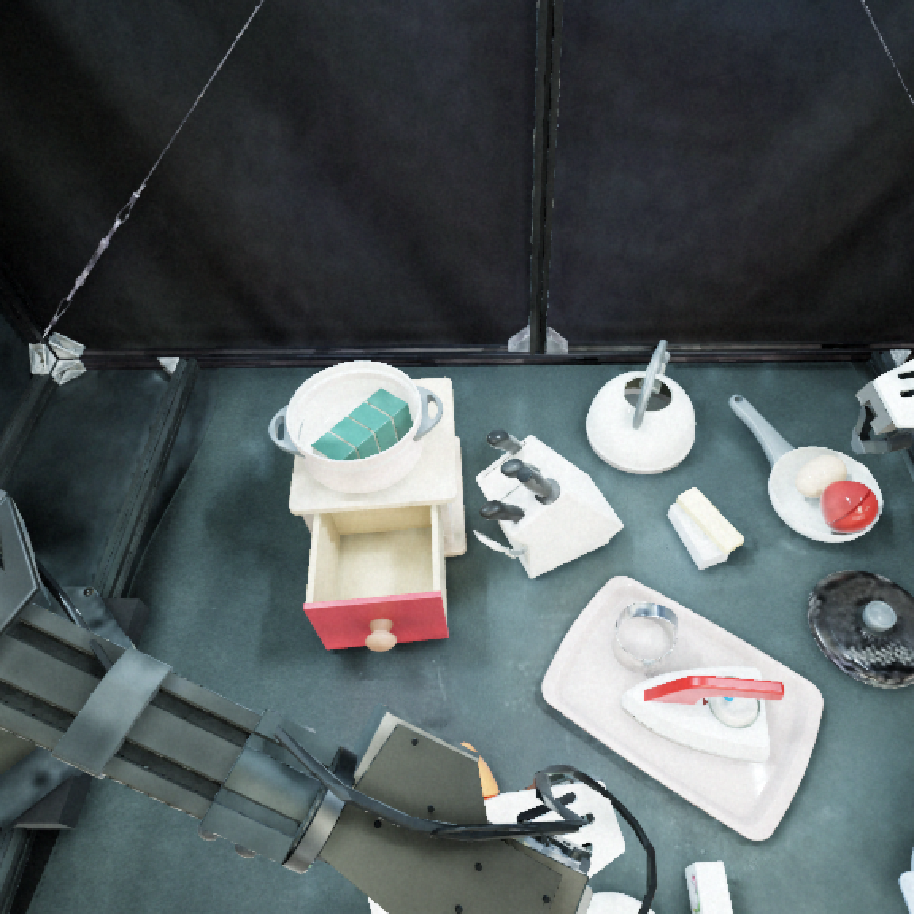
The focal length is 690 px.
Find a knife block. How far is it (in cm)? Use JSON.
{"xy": [583, 508], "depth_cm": 62.0}
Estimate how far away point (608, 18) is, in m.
0.572
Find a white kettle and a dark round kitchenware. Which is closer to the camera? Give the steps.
White kettle: at (664, 422), depth ≈ 72.6 cm
Dark round kitchenware: at (875, 621), depth ≈ 62.7 cm
Compare the depths: 62.7 < 72.6
Answer: dark round kitchenware
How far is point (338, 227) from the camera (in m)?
0.727
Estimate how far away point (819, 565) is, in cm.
69.4
